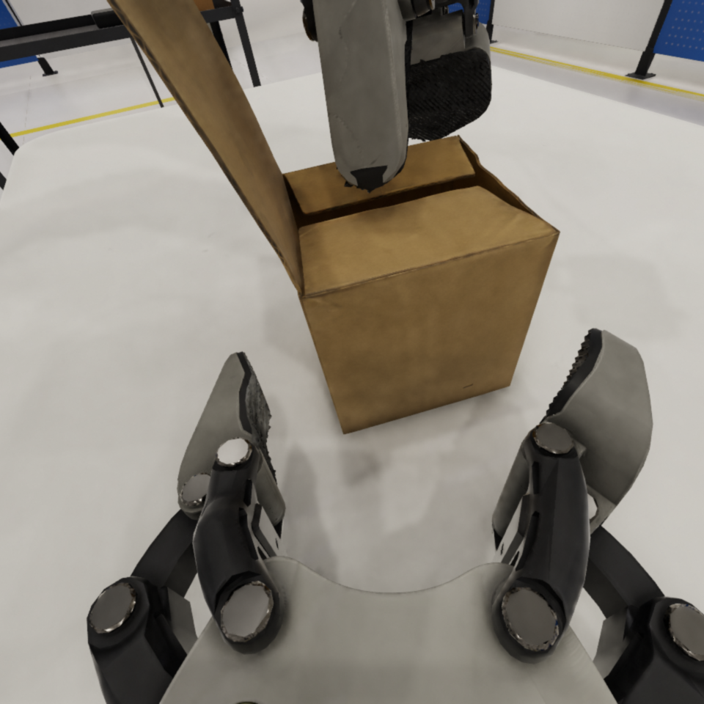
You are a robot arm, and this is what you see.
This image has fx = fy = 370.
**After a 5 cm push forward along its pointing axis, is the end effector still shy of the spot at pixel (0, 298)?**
yes

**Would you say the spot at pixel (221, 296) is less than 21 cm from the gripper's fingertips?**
yes

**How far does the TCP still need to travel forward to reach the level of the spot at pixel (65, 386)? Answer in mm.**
24 mm

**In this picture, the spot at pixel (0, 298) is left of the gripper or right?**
left

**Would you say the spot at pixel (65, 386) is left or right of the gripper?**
left

